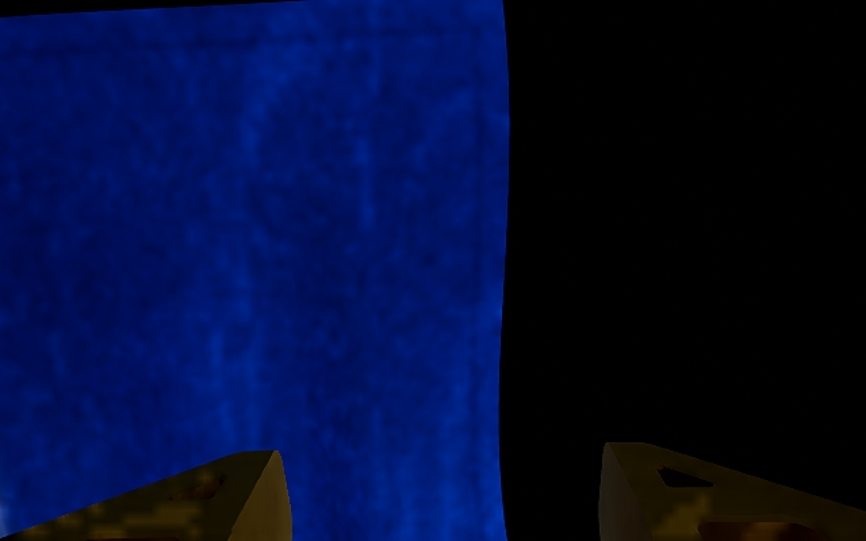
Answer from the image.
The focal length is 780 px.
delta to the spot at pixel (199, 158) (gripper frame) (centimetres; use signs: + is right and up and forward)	-4, +2, +4
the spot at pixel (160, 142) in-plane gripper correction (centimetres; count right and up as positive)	-4, +3
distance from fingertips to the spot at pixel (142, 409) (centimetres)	5
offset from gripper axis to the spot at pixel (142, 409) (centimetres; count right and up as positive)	-5, -1
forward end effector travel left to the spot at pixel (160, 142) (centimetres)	4
